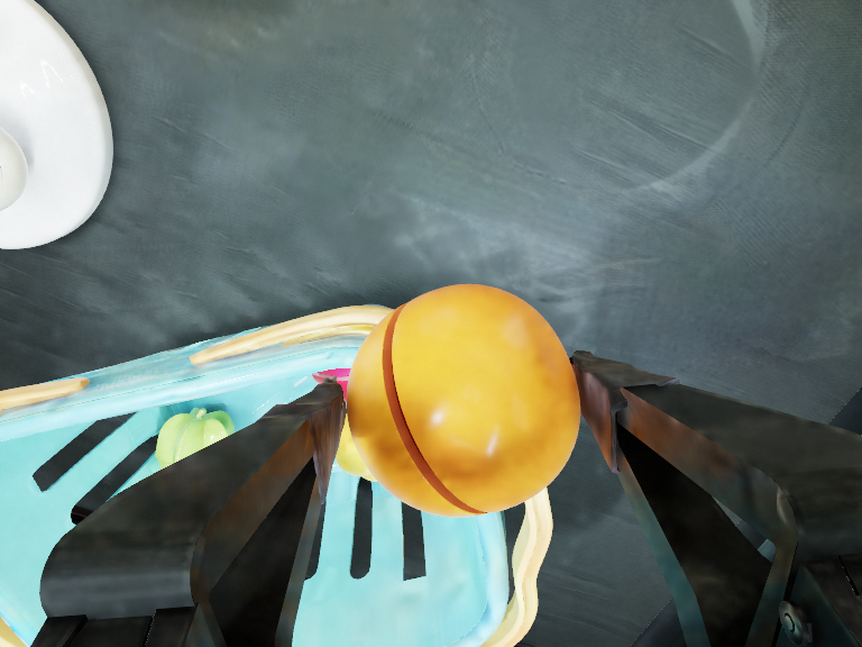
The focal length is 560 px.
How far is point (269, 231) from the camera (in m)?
0.316
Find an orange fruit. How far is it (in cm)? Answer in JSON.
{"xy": [461, 391], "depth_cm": 11.7}
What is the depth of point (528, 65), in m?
0.276
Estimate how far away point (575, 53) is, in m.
0.273
